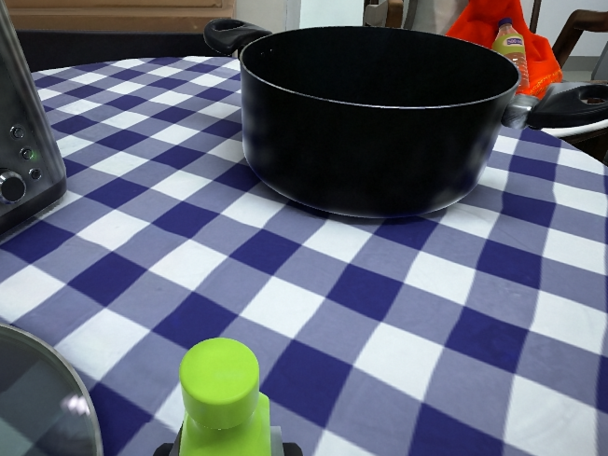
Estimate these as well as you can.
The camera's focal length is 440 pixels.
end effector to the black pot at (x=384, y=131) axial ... 14 cm
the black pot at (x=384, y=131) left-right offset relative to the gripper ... 10 cm right
